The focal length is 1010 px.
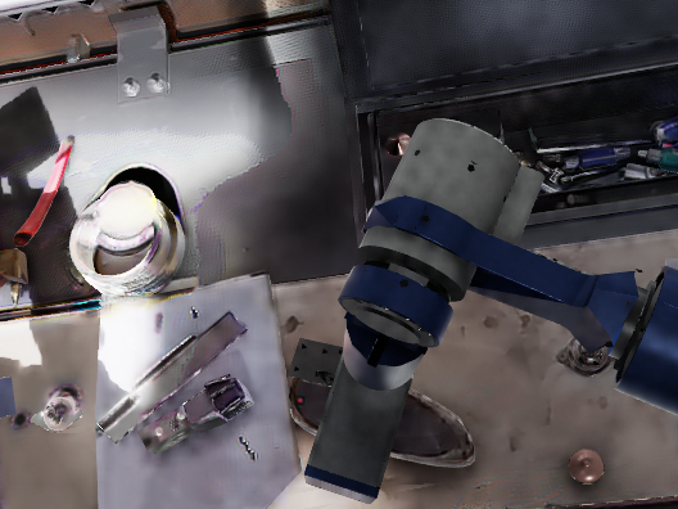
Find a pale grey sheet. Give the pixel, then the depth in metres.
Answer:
[221, 483], 0.796 metres

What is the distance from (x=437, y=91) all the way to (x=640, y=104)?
198 mm

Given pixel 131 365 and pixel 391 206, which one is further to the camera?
pixel 131 365

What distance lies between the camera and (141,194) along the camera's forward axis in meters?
0.869

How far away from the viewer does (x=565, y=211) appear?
2.766ft

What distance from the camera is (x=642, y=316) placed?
1.416 feet

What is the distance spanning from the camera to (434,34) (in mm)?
890

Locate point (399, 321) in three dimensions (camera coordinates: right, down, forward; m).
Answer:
(0.027, 0.030, 0.445)

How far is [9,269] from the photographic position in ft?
2.956

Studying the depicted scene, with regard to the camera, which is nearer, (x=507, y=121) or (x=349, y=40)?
(x=349, y=40)

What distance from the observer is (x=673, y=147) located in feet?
3.096

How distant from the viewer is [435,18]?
0.884 meters

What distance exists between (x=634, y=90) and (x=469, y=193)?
0.528 m

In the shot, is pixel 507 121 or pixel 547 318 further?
pixel 507 121

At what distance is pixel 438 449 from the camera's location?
2.466 feet

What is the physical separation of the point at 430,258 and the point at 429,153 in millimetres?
51

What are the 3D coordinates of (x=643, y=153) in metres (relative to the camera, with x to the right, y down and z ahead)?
(0.279, -0.092, 0.931)

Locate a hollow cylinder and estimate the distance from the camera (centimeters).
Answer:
(172, 258), 87.4 centimeters

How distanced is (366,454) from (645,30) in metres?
0.495
